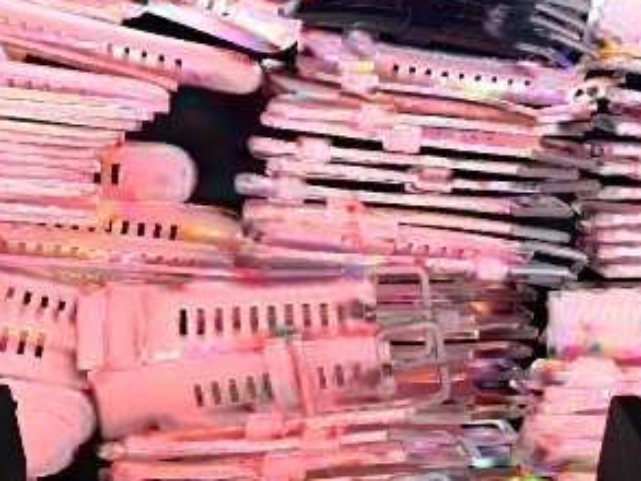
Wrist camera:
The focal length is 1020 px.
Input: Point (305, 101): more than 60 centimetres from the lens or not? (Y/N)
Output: N.
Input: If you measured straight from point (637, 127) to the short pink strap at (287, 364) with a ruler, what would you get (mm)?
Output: 120 millimetres.
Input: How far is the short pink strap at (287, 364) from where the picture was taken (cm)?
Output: 27 centimetres.
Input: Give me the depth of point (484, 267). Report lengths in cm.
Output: 29 centimetres.
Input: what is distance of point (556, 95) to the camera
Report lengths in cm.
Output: 30 centimetres.
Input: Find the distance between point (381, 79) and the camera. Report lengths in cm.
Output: 30 centimetres.
